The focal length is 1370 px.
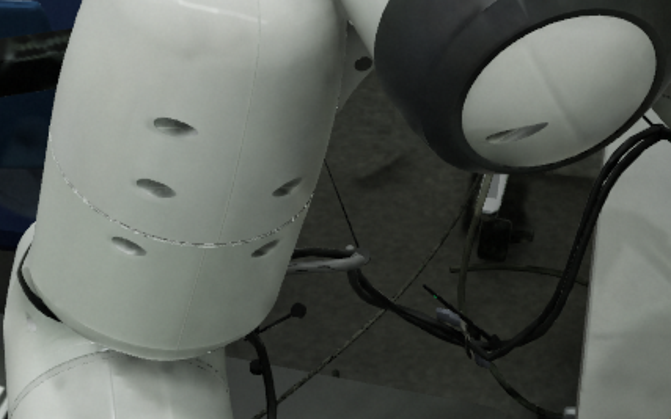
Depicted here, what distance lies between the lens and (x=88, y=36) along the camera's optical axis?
498 mm

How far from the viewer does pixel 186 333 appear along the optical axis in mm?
567

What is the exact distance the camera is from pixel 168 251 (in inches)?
20.85

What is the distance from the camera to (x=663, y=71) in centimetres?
45.1

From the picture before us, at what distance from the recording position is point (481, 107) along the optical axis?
1.432 ft

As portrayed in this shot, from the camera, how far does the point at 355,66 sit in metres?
0.529

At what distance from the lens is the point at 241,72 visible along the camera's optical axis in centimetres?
47.7

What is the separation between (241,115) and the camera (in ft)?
1.601

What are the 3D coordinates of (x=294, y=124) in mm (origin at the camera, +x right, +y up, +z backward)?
(-15, 31, -504)

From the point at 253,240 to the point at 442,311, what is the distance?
0.309 metres

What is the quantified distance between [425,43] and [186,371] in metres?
0.286

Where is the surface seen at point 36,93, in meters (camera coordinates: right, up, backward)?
(-0.302, 0.118, -1.406)

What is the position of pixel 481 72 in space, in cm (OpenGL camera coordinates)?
(4.6, 4.3, -42.8)

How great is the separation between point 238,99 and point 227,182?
37 millimetres

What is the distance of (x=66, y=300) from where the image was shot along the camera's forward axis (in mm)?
571
